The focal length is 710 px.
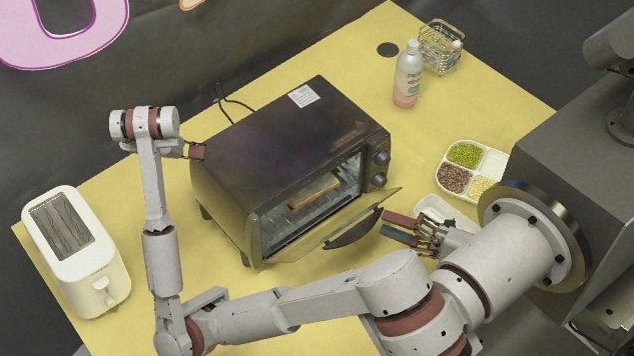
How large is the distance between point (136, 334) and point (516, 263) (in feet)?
2.714

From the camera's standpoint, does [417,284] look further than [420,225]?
No

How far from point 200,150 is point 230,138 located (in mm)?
243

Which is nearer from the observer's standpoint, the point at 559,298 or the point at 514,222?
the point at 514,222

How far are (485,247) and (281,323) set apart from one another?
28.6cm

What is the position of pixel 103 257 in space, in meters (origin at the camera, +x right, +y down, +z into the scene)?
(-0.410, 0.154, 1.336)

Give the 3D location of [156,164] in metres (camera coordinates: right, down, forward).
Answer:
(-0.228, -0.019, 0.994)

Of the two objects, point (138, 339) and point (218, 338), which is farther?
point (138, 339)

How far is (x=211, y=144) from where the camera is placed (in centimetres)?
145.8

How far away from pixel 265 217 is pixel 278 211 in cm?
5.9

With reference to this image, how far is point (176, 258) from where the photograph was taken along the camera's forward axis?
103.0 centimetres

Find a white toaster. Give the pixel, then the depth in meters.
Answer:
[89,262], 1.328 meters

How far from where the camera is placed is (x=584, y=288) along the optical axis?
3.278 feet

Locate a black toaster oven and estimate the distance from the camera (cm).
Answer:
(309,138), 147.2 cm

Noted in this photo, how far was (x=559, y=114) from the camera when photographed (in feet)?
3.215

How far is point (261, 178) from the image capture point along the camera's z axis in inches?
55.38

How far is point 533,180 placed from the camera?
958 millimetres

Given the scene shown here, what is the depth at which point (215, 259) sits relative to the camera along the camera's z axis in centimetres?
153.1

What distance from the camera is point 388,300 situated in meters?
0.841

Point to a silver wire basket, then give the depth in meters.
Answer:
(437,62), 1.902 meters
